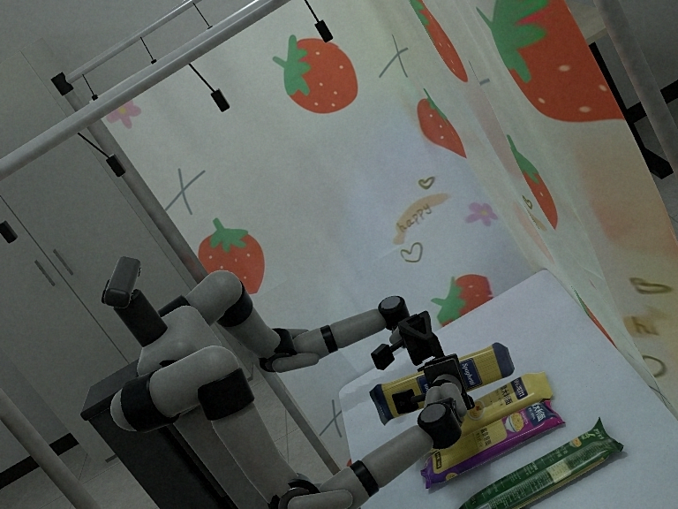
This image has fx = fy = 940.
At what distance from the camera does the spot at pixel (653, 94) appear? [m] Number only.
1.06
From this vantage point, how far off is the green pasta bag @ (570, 455)? [m] Number only.
1.65
nearer the camera? the spot at pixel (59, 135) or the spot at pixel (541, 453)
spot at pixel (59, 135)
In this picture, how far from the camera is the spot at pixel (367, 490)? [m] Number only.
1.59
Quick one: depth of the spot at pixel (470, 351)? [m] Number only.
2.18
